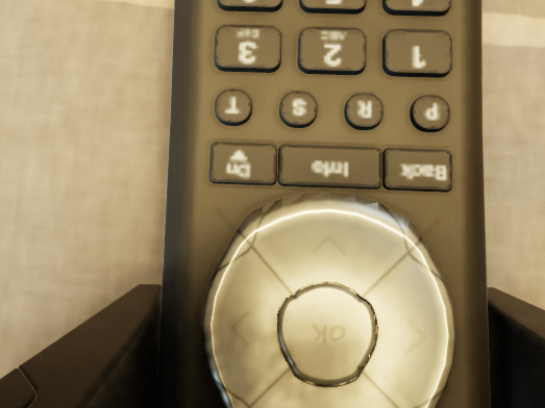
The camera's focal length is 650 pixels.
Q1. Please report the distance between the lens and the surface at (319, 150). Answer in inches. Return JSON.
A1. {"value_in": 3.7}

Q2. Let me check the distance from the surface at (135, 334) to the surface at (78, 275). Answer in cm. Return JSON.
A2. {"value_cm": 3.0}

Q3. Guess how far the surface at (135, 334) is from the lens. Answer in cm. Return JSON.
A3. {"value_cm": 8.4}

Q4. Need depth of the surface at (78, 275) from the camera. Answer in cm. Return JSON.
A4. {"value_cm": 10.9}

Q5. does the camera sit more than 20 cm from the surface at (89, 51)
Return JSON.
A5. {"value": false}

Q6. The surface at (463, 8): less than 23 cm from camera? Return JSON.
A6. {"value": true}

